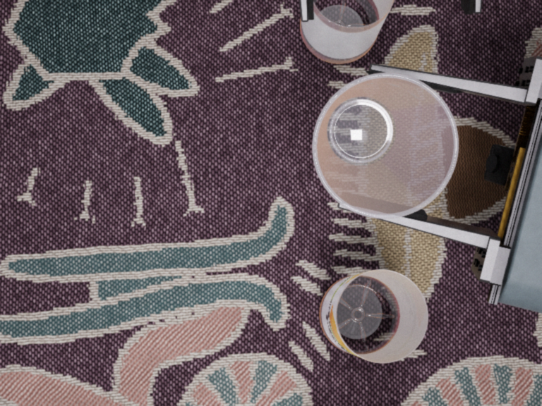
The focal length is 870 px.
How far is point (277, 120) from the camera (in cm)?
67.0
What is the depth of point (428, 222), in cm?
50.9
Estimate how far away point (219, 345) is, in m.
0.647
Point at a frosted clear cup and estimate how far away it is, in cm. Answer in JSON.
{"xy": [406, 128], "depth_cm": 58.6}
